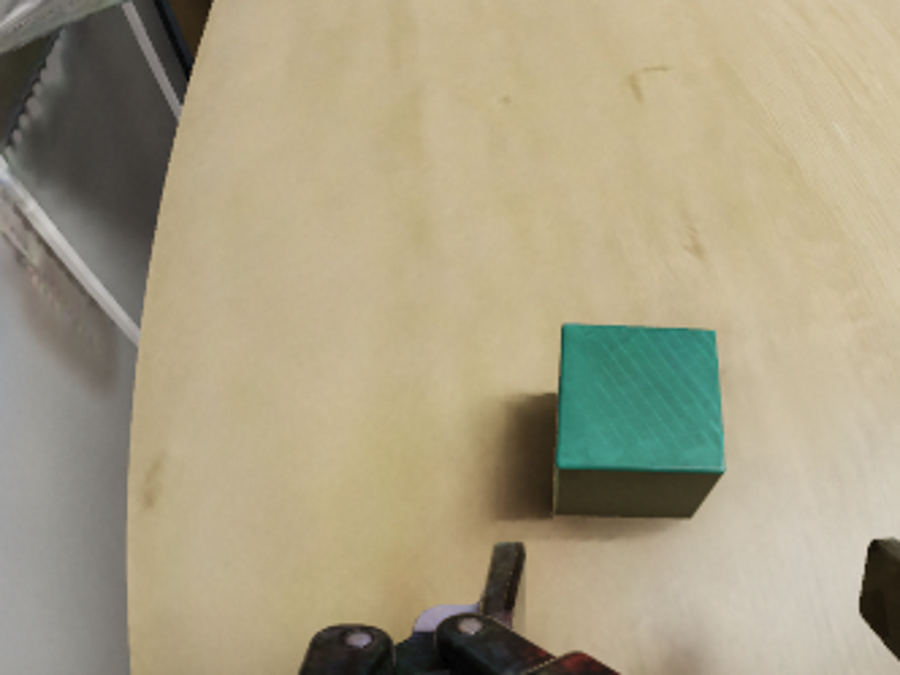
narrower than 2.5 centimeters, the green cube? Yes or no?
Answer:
no
